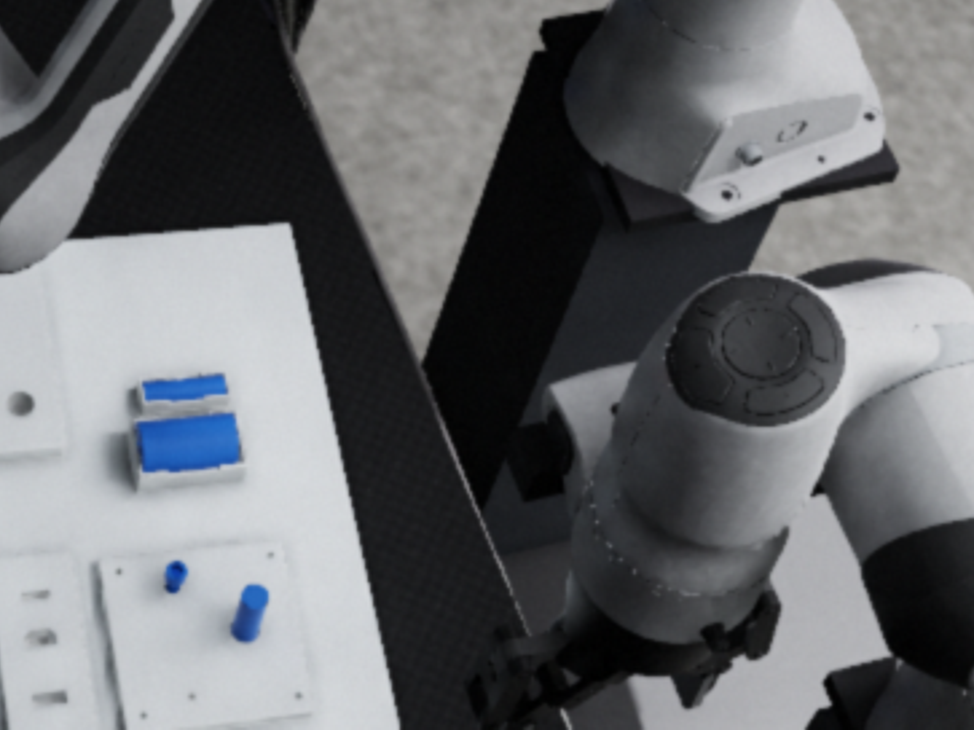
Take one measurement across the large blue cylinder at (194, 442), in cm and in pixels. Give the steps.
True span ~ 6.1 cm
Edge pixels: (137, 448), (238, 438)
Apparent span = sqrt((238 - 137)**2 + (448 - 438)**2) = 101 px
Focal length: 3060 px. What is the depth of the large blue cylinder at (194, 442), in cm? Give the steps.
Depth = focal length * true span / apparent span = 3060 * 6.1 / 101 = 184.8 cm
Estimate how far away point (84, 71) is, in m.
1.531
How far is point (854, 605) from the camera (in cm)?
245.6
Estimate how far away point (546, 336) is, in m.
2.159
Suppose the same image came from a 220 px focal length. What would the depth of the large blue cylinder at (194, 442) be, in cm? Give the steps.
Depth = focal length * true span / apparent span = 220 * 6.1 / 101 = 13.3 cm
